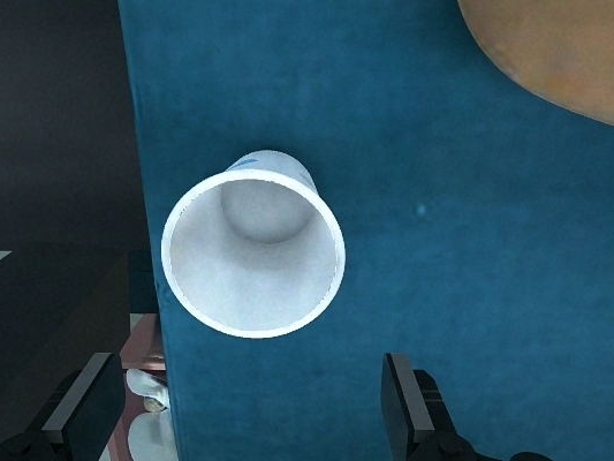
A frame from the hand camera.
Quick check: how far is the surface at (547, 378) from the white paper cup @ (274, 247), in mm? Straight line: 199mm.
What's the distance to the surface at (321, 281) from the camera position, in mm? 211mm, roughly.
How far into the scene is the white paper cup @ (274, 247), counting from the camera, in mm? The camera is 274mm from the white paper cup @ (274, 247).
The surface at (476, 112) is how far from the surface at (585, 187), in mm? They're about 77mm apart.
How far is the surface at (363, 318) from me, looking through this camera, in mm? The surface at (363, 318) sits about 302mm away.
